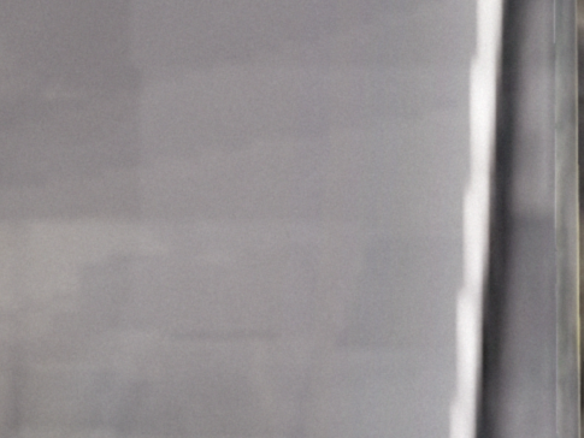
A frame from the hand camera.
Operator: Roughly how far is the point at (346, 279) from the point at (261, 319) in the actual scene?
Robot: 0.008 m
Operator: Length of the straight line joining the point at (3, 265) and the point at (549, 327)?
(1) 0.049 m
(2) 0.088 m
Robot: (1) 0.049 m
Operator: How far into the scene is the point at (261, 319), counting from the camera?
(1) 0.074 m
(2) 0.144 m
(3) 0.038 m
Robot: (1) 0.074 m
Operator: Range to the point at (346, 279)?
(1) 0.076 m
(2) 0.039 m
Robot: (1) 0.076 m
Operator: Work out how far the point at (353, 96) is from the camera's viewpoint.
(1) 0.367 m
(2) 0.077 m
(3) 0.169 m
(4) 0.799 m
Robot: (2) 0.077 m
